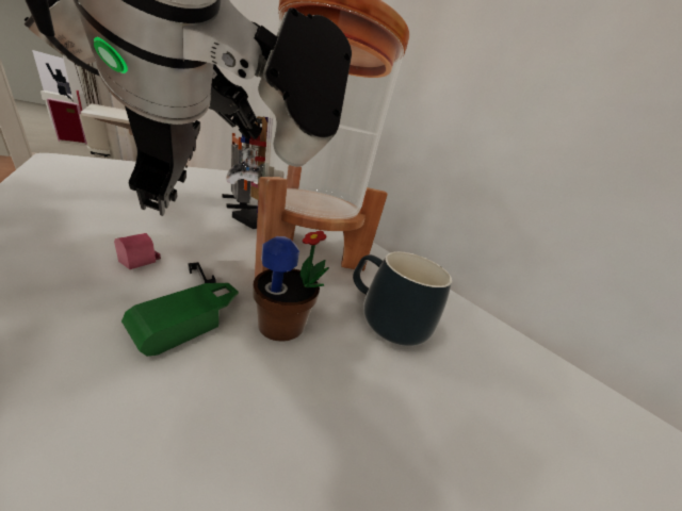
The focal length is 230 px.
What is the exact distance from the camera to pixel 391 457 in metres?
0.17

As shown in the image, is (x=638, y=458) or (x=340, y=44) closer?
(x=340, y=44)

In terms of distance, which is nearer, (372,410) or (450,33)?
(372,410)

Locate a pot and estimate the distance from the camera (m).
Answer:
(296, 299), 0.230 m

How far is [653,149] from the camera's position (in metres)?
0.26

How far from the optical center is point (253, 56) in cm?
12.3

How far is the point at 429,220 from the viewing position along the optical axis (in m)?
0.46

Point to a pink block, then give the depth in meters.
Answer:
[140, 250], 0.290 meters

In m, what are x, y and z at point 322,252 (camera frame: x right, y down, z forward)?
(-0.036, -0.005, 0.449)

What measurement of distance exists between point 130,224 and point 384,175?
48.6 centimetres

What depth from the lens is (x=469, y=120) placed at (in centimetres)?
38.9

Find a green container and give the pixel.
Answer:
(179, 312)

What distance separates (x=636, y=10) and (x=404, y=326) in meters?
0.43

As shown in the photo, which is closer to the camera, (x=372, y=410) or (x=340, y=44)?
(x=340, y=44)

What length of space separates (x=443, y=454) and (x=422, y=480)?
0.03 m

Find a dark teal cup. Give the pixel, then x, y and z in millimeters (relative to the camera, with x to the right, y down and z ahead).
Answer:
[395, 313], at (59, 62, 251)

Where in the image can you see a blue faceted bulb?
(276, 254)

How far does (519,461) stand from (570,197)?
0.32m

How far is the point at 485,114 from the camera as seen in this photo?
37.2 centimetres

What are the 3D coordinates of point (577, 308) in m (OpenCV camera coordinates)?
(0.324, 0.072, 0.322)

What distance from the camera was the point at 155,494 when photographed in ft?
0.43

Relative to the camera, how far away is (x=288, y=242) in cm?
21.5
